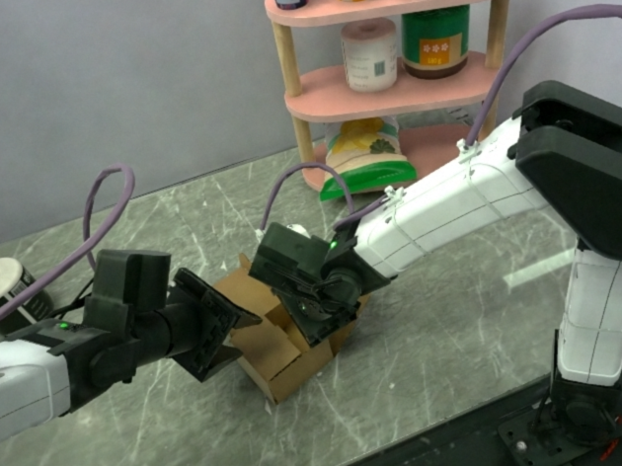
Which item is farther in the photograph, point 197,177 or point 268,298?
point 197,177

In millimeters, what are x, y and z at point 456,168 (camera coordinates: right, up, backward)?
(117, 52, -397)

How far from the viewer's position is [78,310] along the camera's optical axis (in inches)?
35.45

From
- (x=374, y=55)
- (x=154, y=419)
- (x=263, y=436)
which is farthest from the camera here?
(x=374, y=55)

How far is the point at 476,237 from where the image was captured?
0.871 m

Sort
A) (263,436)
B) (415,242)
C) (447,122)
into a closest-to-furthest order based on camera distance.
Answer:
(415,242) < (263,436) < (447,122)

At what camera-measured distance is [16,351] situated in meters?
0.395

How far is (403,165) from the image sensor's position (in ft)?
3.033

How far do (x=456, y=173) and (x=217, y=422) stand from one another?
1.663ft

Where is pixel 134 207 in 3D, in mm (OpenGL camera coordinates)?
(-376, 53, -1089)

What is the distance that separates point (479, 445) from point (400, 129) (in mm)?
729

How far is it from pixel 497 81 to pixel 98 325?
1.336 feet

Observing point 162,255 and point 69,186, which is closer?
point 162,255

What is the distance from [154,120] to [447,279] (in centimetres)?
65.5

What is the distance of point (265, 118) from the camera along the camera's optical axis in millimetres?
1098

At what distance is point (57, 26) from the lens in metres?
0.874

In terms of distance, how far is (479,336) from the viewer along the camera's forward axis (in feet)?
2.396

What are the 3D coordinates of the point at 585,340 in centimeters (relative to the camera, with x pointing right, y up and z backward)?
(26.1, -10.1, -45.8)

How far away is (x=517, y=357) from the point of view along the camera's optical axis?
695 mm

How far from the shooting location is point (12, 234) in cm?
108.4

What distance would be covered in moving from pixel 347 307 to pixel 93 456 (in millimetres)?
450

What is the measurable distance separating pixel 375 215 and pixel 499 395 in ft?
1.202

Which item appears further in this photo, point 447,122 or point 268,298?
point 447,122
